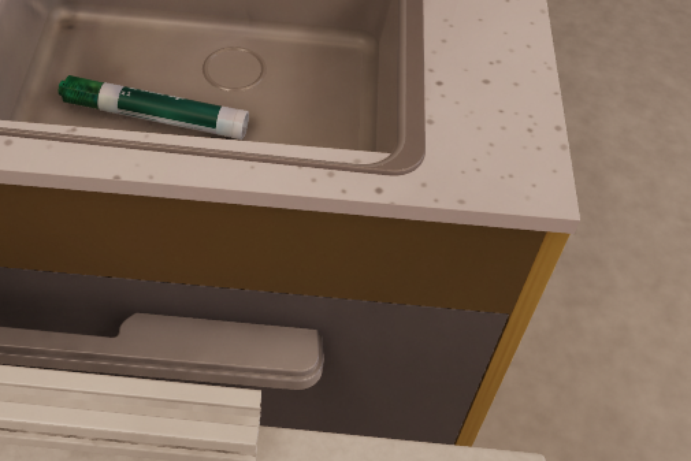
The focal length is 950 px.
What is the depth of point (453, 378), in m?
0.592
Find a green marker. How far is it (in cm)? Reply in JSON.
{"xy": [121, 95], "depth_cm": 57.4}
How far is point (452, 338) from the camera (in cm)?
55.7
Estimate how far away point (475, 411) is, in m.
0.623
